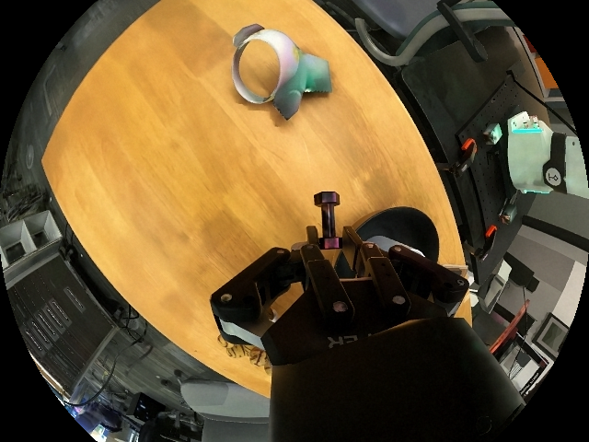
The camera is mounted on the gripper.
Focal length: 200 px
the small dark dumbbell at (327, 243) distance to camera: 6.3 inches
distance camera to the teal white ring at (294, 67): 7.5 inches
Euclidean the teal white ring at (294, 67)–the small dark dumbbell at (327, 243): 7.9 inches
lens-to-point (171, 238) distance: 10.4 inches
